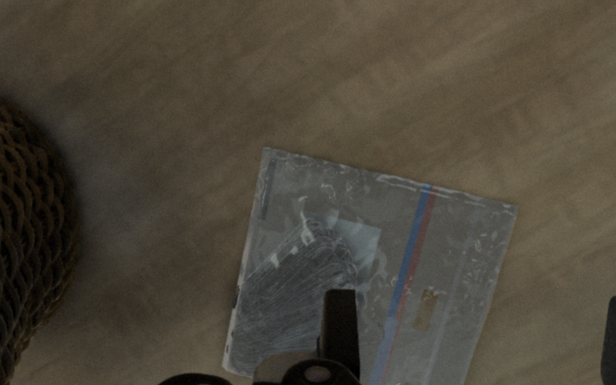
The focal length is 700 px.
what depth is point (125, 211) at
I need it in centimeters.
28.3 centimeters

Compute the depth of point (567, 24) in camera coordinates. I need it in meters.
0.241 meters

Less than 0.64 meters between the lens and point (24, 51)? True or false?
True

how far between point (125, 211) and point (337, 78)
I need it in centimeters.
10.1 centimeters

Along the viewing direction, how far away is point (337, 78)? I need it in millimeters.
256 millimeters

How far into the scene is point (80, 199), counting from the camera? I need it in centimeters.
28.4 centimeters

